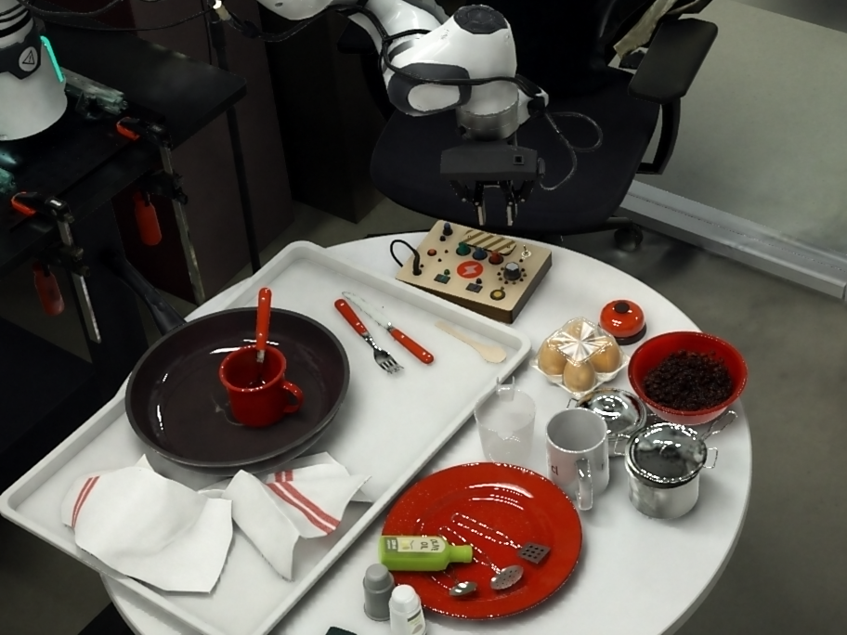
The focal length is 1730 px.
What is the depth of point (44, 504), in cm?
232.6
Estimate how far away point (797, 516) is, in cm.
317.6
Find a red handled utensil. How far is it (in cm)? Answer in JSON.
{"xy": [262, 343], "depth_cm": 239.8}
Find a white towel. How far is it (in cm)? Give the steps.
Position in the image: (176, 525)
Edge pixels: (122, 573), (172, 480)
Apparent span = √((172 - 122)² + (573 - 480)²) = 106 px
True span ≈ 13.2 cm
Distance from the camera = focal length · true span / apparent span = 1730 · 13.2 / 106 = 215.4 cm
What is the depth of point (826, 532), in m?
3.144
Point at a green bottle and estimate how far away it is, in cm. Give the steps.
Position in the image: (415, 550)
Edge pixels: (378, 553), (472, 553)
Apparent span = 472 - 378 = 94 px
True span ≈ 12.1 cm
Distance from the camera = focal length · true span / apparent span = 1730 · 12.1 / 94 = 222.7 cm
